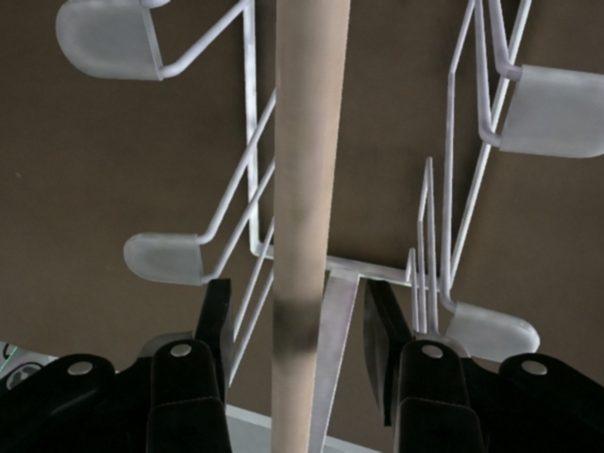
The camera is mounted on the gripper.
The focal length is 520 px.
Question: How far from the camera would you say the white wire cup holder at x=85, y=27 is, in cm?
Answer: 12.0

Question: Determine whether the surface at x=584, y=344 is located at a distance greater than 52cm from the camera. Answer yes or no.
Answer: No

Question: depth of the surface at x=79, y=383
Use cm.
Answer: 9.2

